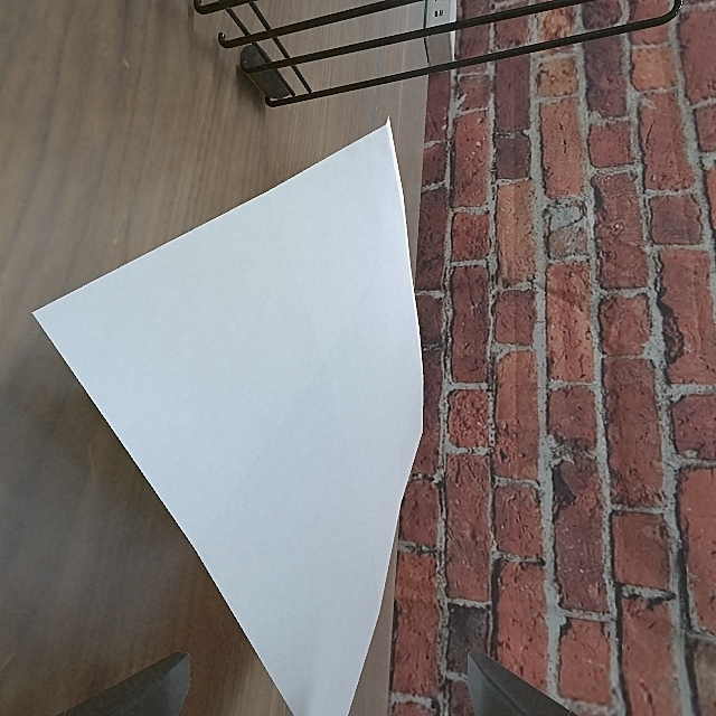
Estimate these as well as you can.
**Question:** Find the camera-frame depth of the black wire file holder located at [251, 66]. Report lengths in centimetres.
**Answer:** approximately 23.5 centimetres

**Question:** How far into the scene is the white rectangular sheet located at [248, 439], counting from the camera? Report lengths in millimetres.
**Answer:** approximately 106 millimetres

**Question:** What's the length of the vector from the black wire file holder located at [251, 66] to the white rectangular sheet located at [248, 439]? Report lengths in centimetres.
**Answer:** approximately 22.2 centimetres

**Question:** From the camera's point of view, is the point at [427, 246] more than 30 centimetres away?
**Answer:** yes

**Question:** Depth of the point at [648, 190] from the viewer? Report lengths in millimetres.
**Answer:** approximately 637 millimetres

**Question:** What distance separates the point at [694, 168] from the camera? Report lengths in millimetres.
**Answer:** approximately 625 millimetres

